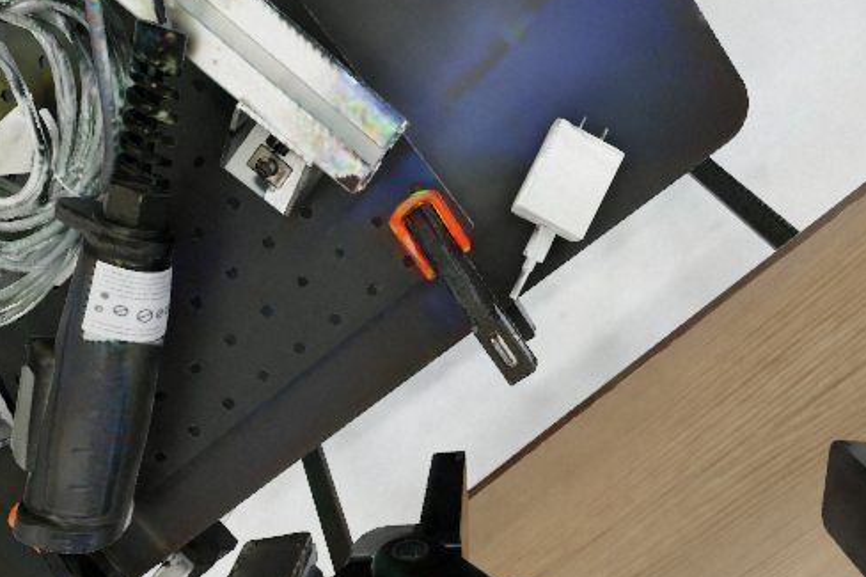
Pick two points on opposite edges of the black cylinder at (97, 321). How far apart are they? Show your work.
Actual span ≈ 24.9 cm
Endpoints: (59, 551), (149, 19)
Span in pixels = √((149 − 59)² + (551 − 19)²) = 540 px
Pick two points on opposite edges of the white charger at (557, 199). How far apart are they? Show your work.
Actual span ≈ 8.8 cm
Endpoints: (510, 296), (590, 135)
Span in pixels = √((590 − 510)² + (296 − 135)²) = 180 px
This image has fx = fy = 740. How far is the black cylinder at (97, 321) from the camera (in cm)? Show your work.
Distance = focal length × actual span / span in pixels = 740 × 24.9 / 540 = 34.1 cm
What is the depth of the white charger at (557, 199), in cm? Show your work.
Distance = focal length × actual span / span in pixels = 740 × 8.8 / 180 = 36.2 cm
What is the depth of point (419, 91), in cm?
37.3
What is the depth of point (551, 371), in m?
1.166
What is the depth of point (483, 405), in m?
1.174
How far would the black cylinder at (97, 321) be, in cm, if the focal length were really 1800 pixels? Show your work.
Distance = focal length × actual span / span in pixels = 1800 × 24.9 / 540 = 83.0 cm
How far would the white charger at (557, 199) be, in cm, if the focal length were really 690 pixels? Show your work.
Distance = focal length × actual span / span in pixels = 690 × 8.8 / 180 = 33.7 cm
